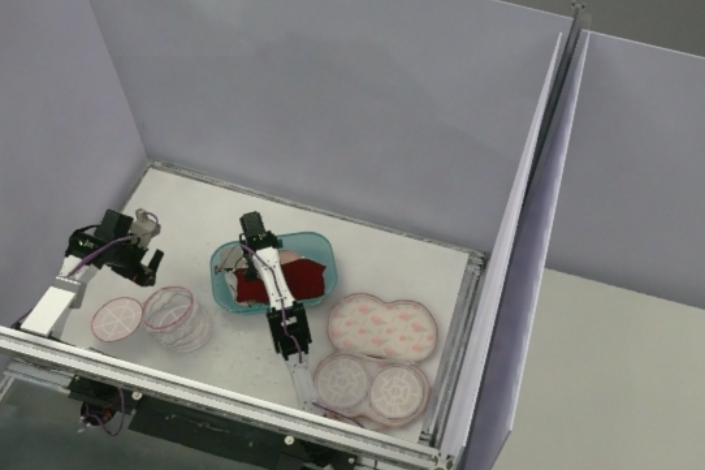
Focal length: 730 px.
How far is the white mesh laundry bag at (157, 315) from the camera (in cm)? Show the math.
Actual span ≈ 31.2 cm
Edge pixels: (100, 308), (211, 323)
Apparent span = √((211 − 100)² + (323 − 308)²) = 112 px
Depth = focal length × actual span ÷ apparent span = 730 × 31.2 ÷ 112 = 203.4 cm
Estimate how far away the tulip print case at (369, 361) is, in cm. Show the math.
Actual span ≈ 27.5 cm
Edge pixels: (326, 355), (421, 369)
Apparent span = √((421 − 326)² + (369 − 355)²) = 96 px
Depth = focal length × actual span ÷ apparent span = 730 × 27.5 ÷ 96 = 209.1 cm
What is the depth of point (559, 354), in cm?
217.1
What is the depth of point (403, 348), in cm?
214.8
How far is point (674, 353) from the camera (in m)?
2.20
